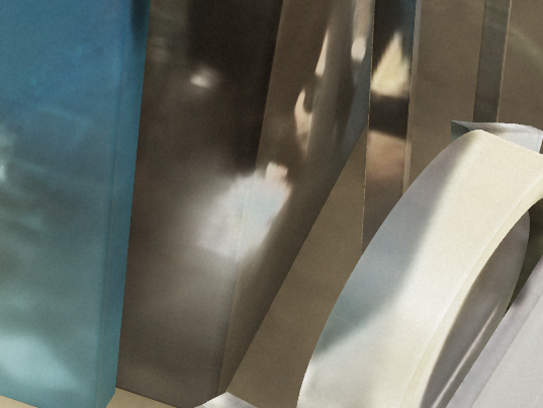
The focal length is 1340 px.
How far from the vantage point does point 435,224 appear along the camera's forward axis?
0.291 meters

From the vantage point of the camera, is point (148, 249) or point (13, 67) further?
point (148, 249)

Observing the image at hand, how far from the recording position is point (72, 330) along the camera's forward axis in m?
1.347

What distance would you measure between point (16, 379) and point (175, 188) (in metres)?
0.281

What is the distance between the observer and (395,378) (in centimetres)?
28.6

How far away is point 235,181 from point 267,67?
12.8 cm

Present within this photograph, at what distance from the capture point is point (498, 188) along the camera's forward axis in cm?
29.6

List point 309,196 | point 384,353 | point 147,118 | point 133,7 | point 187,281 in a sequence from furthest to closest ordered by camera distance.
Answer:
point 309,196 → point 187,281 → point 147,118 → point 133,7 → point 384,353

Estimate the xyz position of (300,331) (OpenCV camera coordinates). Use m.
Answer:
(0.035, 0.151, 1.593)

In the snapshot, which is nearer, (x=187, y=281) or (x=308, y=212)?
(x=187, y=281)

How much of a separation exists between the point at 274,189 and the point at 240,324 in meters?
0.152

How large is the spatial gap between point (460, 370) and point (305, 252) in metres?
1.390

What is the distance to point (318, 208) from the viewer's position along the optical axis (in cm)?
175.8

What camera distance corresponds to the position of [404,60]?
1.092m

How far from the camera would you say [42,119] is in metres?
1.226

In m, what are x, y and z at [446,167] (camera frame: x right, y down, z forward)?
(0.039, -0.008, 0.301)

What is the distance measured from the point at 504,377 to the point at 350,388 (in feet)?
0.212

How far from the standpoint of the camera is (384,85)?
1109 millimetres

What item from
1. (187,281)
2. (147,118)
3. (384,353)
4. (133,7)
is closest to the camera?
(384,353)

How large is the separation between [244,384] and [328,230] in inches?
13.14

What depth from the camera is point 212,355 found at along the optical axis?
54.93 inches

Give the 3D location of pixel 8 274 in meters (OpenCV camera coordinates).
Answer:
(-0.259, 0.070, 1.335)

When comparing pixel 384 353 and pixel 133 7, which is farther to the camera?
pixel 133 7
